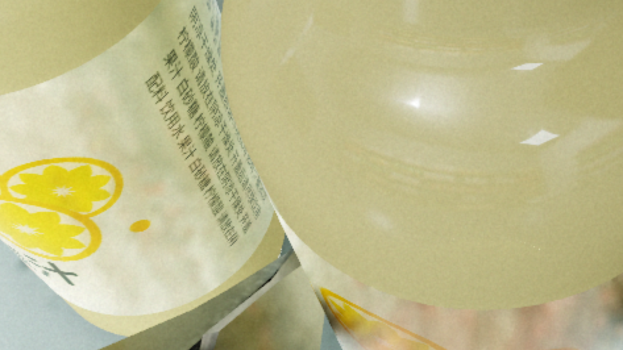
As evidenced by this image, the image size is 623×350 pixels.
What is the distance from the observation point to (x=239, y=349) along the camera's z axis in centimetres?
10.3

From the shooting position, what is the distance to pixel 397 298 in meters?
0.09

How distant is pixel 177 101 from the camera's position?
0.15m

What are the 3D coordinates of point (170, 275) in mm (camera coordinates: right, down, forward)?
(-31, 23, 187)

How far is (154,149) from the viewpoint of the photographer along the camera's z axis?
0.506 ft

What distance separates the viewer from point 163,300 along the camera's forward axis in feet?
0.64

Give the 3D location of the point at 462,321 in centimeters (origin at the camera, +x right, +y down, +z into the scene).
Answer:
(1.9, 1.8, 9.5)

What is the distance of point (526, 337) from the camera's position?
99 millimetres

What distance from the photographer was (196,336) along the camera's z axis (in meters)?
0.10

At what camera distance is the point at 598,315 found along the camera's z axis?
0.10 m

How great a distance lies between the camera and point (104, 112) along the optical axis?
0.462 ft
